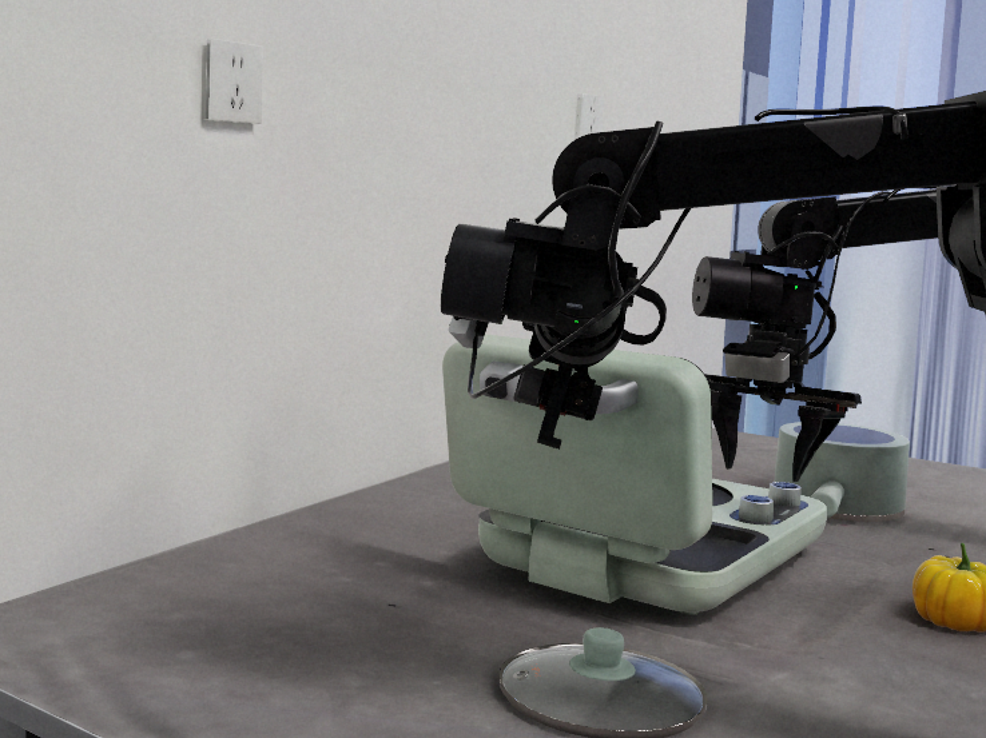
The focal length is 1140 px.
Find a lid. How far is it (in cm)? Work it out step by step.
Pixel: (632, 709)
Opposite edges: (503, 664), (706, 704)
Span in pixels = √((706 − 503)² + (704 − 664)²) = 207 px
True span ≈ 15.6 cm
Distance = focal length × true span ÷ span in pixels = 1140 × 15.6 ÷ 207 = 85.9 cm
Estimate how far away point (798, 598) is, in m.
1.113
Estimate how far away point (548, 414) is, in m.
0.827
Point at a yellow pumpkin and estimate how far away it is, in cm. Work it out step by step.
Pixel: (943, 586)
Opposite edges: (937, 625), (984, 564)
Span in pixels = √((984 − 937)² + (625 − 564)²) = 77 px
True span ≈ 7.3 cm
Distance = focal length × true span ÷ span in pixels = 1140 × 7.3 ÷ 77 = 108.1 cm
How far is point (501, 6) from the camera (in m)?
1.652
